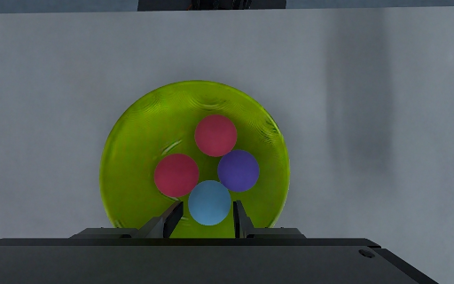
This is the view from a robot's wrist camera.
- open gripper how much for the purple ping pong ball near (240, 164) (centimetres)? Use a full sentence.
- Edge to edge, the purple ping pong ball near (240, 164) spans 3.7 cm.
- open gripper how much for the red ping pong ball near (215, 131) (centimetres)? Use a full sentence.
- Edge to edge, the red ping pong ball near (215, 131) spans 3.7 cm.
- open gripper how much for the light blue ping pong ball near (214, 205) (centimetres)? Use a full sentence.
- Edge to edge, the light blue ping pong ball near (214, 205) spans 3.6 cm.
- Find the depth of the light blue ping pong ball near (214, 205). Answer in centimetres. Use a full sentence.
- Relative to the camera, the light blue ping pong ball near (214, 205) sits at a depth of 14.1 cm.
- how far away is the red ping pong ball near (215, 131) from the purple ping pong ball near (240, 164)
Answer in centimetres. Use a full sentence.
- Taking depth into account, the purple ping pong ball near (240, 164) and the red ping pong ball near (215, 131) are 3.5 cm apart.
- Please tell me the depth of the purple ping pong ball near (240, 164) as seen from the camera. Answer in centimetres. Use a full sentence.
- The purple ping pong ball near (240, 164) appears at a camera distance of 14.6 cm.
